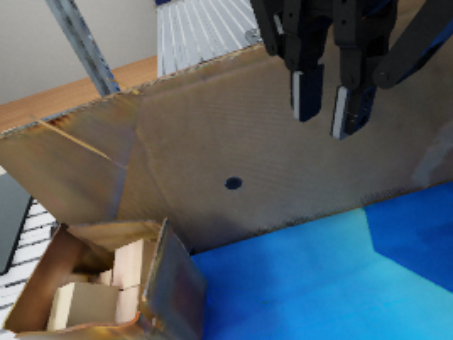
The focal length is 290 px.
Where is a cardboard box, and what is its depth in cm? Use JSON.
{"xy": [31, 310], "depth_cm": 28.2}
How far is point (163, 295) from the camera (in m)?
0.28
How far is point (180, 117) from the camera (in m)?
0.30
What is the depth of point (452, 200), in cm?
41.0
